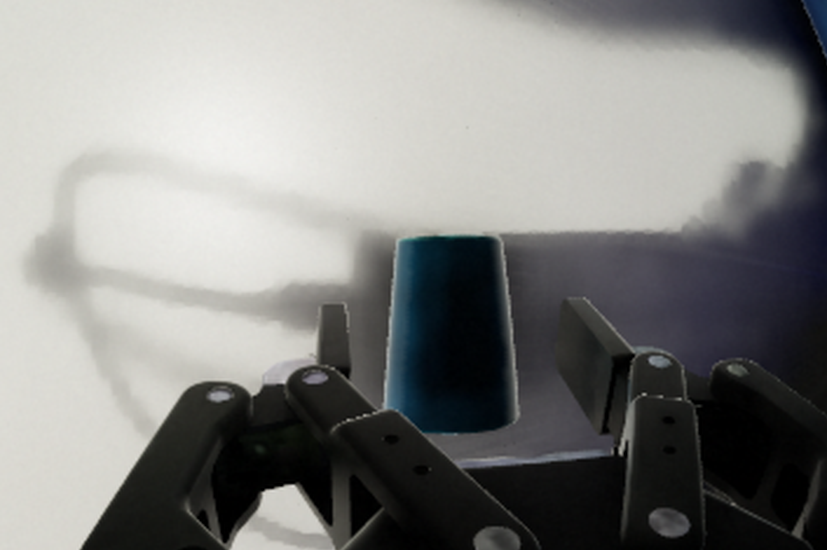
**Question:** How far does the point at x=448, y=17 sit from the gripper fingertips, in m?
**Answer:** About 0.099 m.

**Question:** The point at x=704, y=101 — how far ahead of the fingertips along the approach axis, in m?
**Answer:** That'd be 0.043 m.

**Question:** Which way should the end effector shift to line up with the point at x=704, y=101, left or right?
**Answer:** Right, I think.

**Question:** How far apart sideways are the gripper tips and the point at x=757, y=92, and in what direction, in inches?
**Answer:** 4.9 in to the right, roughly.

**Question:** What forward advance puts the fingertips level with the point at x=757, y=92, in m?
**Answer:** Looks like 0.045 m.

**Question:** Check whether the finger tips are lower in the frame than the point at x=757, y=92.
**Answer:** Yes.

